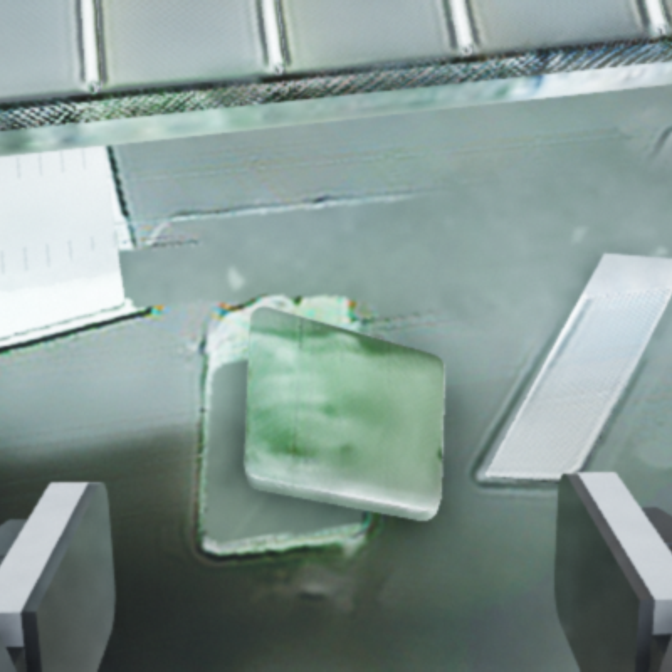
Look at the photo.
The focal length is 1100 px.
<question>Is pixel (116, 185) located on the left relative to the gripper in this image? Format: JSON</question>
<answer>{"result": true}</answer>
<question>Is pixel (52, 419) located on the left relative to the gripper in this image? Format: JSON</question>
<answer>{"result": true}</answer>
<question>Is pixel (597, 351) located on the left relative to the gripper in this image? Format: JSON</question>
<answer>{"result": false}</answer>
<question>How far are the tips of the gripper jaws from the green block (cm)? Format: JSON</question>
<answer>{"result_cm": 6.8}</answer>
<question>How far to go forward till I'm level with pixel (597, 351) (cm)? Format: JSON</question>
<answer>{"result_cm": 8.8}</answer>
